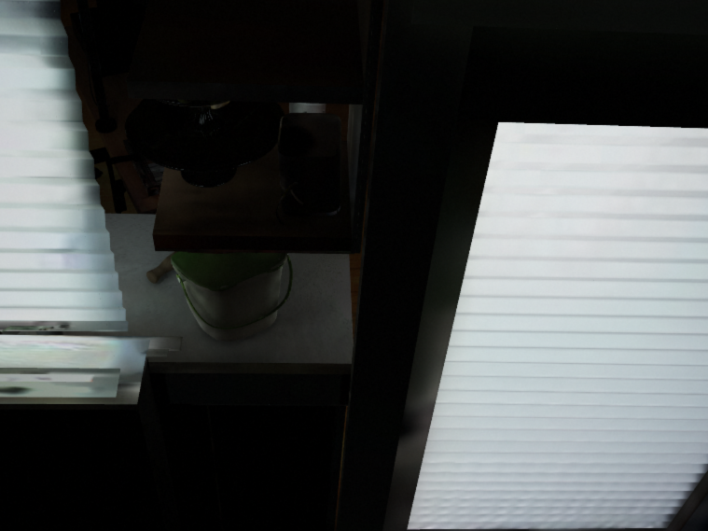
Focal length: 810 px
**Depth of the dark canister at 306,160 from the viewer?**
1.53 m.

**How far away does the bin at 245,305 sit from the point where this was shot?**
1.98 m.

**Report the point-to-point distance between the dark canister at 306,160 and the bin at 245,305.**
0.56 m.

